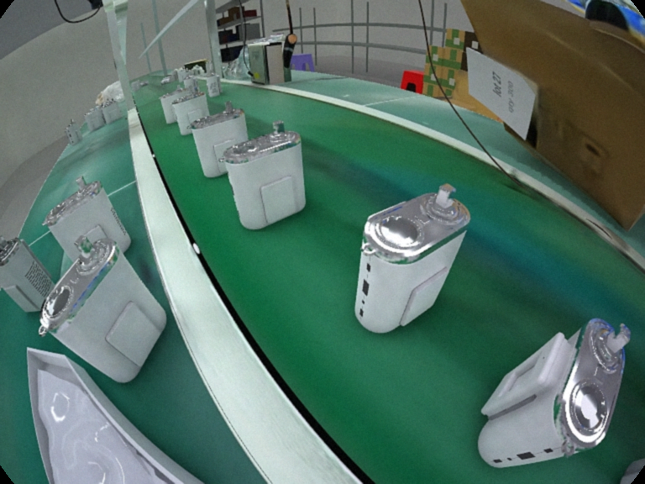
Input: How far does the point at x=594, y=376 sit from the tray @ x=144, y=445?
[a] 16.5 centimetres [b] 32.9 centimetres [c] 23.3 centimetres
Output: [c]
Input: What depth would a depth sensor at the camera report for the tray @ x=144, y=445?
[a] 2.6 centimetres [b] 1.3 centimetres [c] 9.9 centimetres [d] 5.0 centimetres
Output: [c]
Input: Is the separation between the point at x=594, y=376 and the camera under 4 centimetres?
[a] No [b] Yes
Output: [a]
